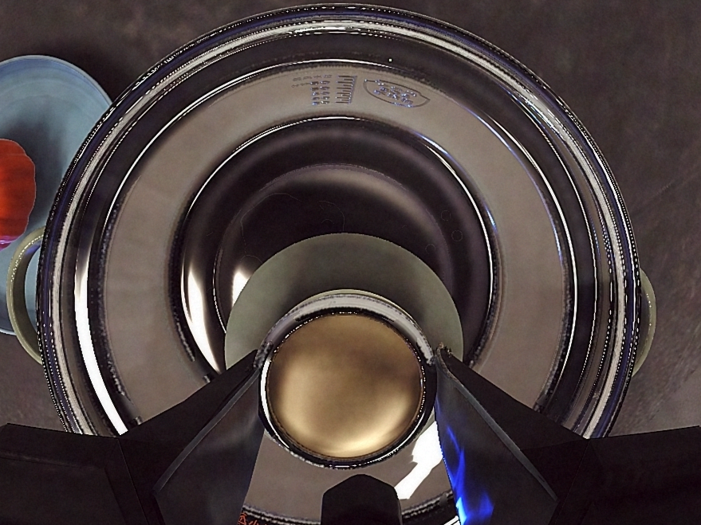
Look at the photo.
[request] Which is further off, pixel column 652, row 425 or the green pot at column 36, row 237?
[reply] Measured from the camera, the farther of pixel column 652, row 425 and the green pot at column 36, row 237 is pixel column 652, row 425.
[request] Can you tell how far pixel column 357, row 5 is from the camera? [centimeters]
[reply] Pixel column 357, row 5 is at a depth of 15 cm.
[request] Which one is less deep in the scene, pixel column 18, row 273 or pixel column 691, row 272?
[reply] Looking at pixel column 18, row 273 and pixel column 691, row 272, the camera sits closer to pixel column 18, row 273.
